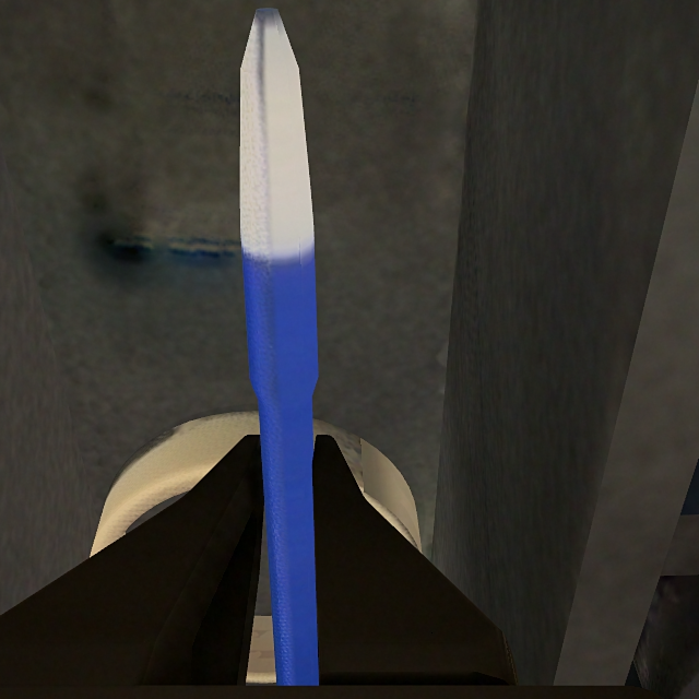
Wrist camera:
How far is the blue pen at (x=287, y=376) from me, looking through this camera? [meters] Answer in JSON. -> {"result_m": 0.138}
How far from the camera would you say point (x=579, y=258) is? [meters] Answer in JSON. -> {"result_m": 0.093}
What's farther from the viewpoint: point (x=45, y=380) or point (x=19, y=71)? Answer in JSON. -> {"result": "point (x=45, y=380)"}
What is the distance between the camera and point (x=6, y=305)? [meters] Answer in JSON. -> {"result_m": 0.168}
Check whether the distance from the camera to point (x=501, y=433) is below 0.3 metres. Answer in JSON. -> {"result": true}
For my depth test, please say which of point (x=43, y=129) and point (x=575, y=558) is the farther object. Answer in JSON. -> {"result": "point (x=43, y=129)"}
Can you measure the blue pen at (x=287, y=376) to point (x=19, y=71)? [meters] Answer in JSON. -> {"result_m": 0.080}
